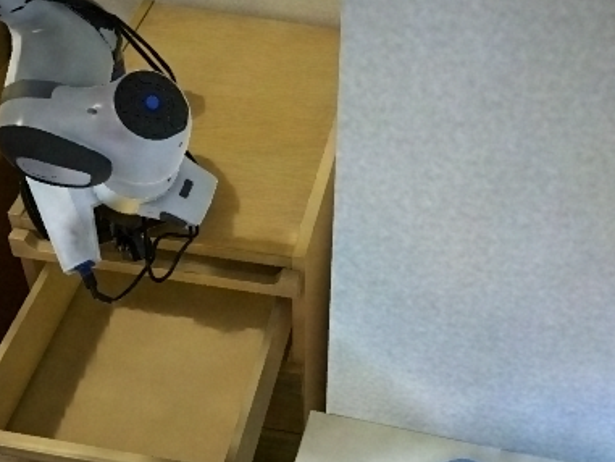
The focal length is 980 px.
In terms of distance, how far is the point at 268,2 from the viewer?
5.335ft

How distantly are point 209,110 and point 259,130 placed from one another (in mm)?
88

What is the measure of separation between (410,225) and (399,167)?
0.060m

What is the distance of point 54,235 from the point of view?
1030 mm

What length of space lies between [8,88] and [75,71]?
0.063 metres

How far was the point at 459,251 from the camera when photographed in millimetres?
818

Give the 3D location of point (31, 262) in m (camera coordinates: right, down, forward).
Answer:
(-0.373, 0.043, 1.347)

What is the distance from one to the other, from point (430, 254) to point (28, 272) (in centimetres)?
72.2

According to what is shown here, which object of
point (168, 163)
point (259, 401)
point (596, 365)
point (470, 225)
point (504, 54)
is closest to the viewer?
point (504, 54)

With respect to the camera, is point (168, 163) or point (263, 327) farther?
point (263, 327)

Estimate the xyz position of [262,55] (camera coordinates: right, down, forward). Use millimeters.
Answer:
(-71, -277, 1568)

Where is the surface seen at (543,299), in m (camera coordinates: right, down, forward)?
(0.201, 0.058, 0.830)

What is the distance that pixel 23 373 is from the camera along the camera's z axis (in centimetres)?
130.5

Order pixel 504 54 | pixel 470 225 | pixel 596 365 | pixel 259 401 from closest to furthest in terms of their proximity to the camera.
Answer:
pixel 504 54 → pixel 470 225 → pixel 596 365 → pixel 259 401

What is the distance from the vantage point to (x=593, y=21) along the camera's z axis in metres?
0.652

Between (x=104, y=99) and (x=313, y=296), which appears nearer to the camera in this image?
(x=104, y=99)

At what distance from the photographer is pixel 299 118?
1.448 meters

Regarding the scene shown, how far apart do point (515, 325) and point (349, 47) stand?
30.2 centimetres

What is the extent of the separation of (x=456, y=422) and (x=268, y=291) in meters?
0.368

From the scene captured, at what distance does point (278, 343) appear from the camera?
1.314m

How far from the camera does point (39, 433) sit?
1265 millimetres

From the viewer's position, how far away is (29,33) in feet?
3.101

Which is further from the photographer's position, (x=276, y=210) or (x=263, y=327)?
(x=263, y=327)
